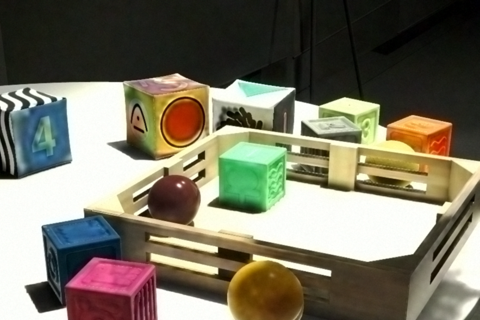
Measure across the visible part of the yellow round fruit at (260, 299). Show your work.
Physical size ≈ 5.7 cm
Endpoints: (227, 299), (303, 299)
Size in the image = 303 - 227 = 76 px
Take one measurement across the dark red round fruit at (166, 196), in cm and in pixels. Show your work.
Physical size ≈ 5.0 cm
Endpoints: (148, 193), (199, 203)
Size in the image = √((199 - 148)² + (203 - 193)²) = 52 px
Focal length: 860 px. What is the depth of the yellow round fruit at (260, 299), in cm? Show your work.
Depth = focal length · physical size / size in the image = 860 · 5.7 / 76 = 64.5 cm
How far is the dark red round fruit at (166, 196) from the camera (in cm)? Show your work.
Depth = focal length · physical size / size in the image = 860 · 5.0 / 52 = 82.7 cm
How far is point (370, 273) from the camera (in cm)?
65.3
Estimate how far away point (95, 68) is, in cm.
237.4
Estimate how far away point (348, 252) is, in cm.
78.6
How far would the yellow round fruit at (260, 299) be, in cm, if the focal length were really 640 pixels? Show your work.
Depth = focal length · physical size / size in the image = 640 · 5.7 / 76 = 48.0 cm
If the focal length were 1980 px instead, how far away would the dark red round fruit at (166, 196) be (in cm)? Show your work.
Depth = focal length · physical size / size in the image = 1980 · 5.0 / 52 = 190.4 cm
